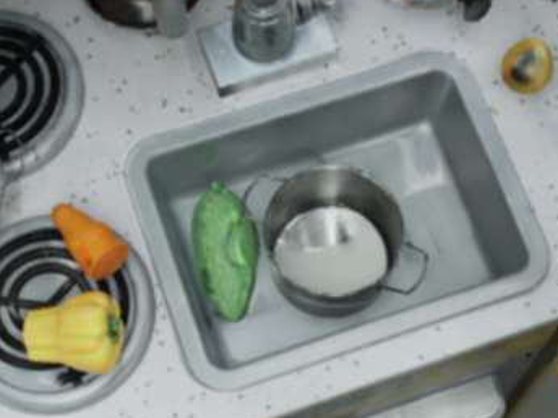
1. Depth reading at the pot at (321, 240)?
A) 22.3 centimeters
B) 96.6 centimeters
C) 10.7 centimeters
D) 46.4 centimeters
B) 96.6 centimeters
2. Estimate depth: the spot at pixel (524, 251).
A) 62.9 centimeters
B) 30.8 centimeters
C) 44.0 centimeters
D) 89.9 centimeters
D) 89.9 centimeters
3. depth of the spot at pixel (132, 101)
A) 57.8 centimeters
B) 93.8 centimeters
B) 93.8 centimeters
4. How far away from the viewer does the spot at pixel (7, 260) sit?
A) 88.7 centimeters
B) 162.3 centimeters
A) 88.7 centimeters
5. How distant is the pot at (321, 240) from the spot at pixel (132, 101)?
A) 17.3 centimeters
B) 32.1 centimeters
A) 17.3 centimeters
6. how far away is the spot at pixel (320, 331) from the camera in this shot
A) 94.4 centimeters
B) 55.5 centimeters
A) 94.4 centimeters
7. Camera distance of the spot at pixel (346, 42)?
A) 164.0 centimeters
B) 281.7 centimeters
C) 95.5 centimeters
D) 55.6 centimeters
C) 95.5 centimeters
